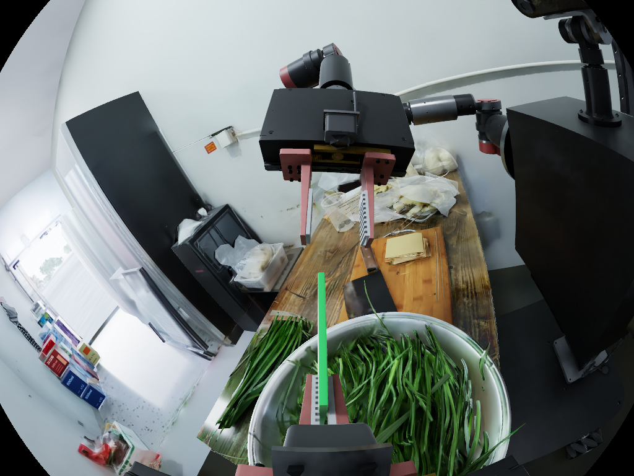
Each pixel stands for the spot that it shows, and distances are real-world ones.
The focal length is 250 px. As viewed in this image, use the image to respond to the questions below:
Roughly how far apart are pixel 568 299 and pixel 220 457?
5.378 ft

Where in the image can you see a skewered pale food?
[418, 205]

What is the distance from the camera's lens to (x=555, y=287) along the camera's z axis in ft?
0.855

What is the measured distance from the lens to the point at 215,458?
92.6 cm

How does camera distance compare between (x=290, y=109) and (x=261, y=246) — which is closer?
(x=290, y=109)

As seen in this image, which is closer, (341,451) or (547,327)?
(341,451)

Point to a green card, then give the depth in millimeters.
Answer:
(322, 275), 148 millimeters

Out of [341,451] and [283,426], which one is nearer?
[341,451]

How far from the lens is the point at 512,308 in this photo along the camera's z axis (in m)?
0.961

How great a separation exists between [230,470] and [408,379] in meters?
1.311

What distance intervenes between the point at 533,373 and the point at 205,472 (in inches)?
65.17

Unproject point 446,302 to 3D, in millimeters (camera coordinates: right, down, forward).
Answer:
(269, 133, 453)

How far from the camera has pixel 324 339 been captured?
0.114m

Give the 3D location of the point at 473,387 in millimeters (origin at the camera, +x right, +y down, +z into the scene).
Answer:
(235, 224, 269)

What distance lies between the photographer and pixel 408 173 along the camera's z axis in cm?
92.8

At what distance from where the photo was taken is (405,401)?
301mm

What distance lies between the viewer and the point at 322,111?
8.47 inches

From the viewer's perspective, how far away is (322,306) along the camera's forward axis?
130mm

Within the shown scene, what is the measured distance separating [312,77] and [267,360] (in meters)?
0.549

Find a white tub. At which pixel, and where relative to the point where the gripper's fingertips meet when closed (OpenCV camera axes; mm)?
[278, 256], offset (-231, 19, 1308)
